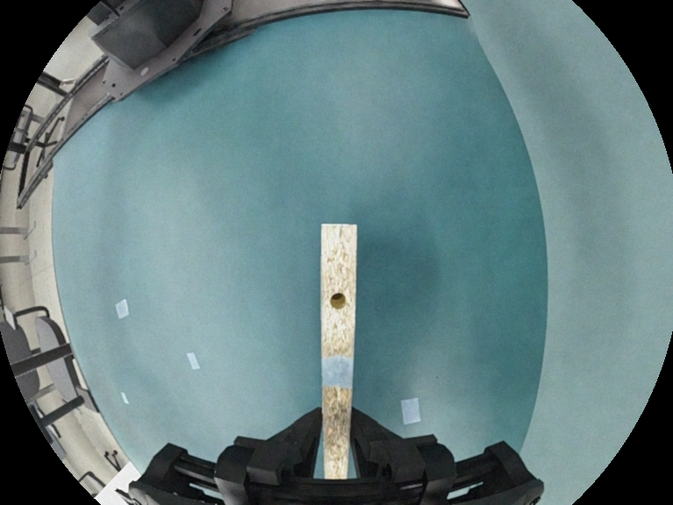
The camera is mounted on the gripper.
Operator: Which lies at the greater depth: pixel [197, 376] or the wooden board near [342, 346]?
Robot: Pixel [197, 376]
Operator: How far is the wooden board near [342, 346] away from pixel [546, 258]? Roughly is fine.
Robot: 0.24m
Operator: Guess how far pixel [152, 204] is from the lens. Roughly is fine.
Robot: 0.19m
Operator: Find out if pixel [546, 258] is farther than 0.4m from the camera
Robot: No
